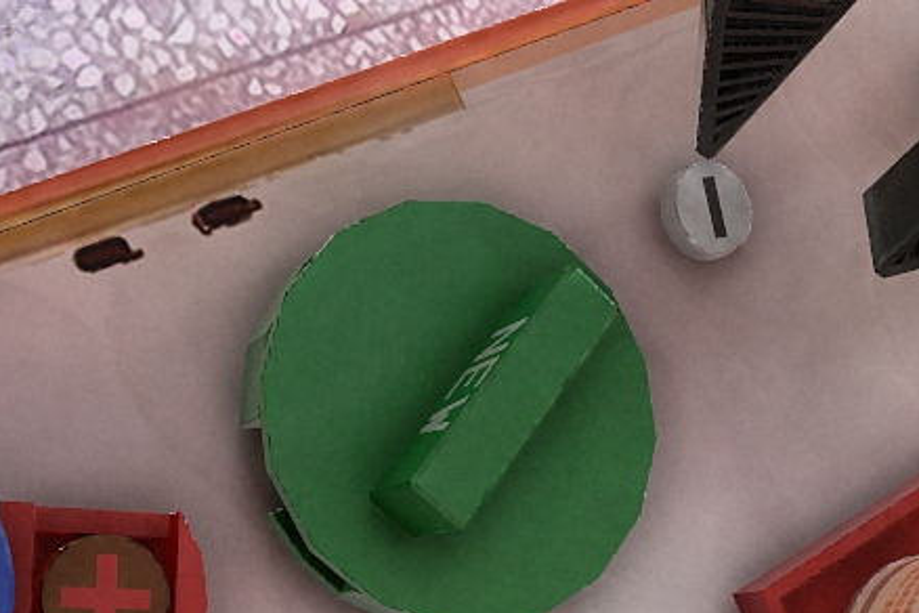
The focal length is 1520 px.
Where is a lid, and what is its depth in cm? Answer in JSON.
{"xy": [529, 410], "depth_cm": 30.1}
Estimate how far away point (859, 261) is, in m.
0.397
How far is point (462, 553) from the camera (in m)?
0.315
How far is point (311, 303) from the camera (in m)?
0.305
